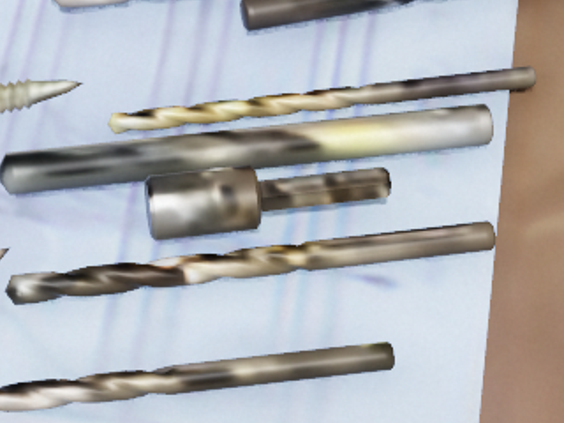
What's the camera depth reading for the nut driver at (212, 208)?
337 millimeters
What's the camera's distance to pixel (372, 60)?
370 millimeters
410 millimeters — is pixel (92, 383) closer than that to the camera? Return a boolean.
true
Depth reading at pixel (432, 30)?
374 millimeters
